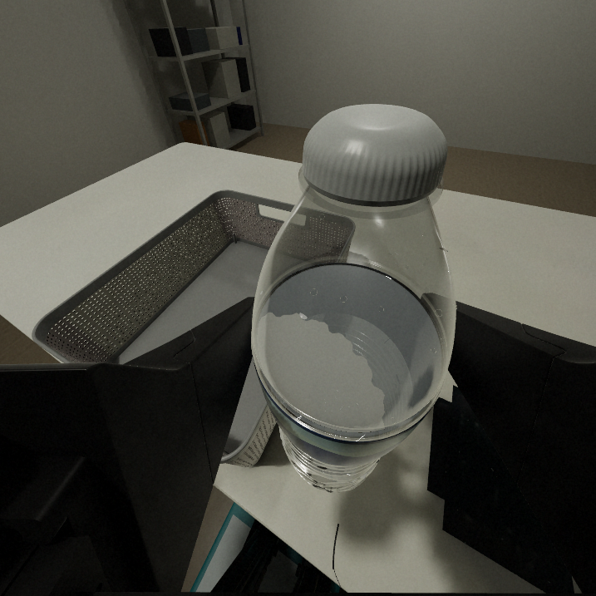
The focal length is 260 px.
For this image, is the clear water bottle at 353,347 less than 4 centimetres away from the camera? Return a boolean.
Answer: False
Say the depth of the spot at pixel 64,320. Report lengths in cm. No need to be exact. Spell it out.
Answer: Thirty-four centimetres
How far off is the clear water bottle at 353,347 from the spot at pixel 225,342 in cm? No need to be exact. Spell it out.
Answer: Four centimetres
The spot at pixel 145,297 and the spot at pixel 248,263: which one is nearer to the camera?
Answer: The spot at pixel 145,297
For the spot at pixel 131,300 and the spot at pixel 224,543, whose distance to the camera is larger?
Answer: The spot at pixel 224,543
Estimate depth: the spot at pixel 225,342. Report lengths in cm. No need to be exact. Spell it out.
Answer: Eight centimetres
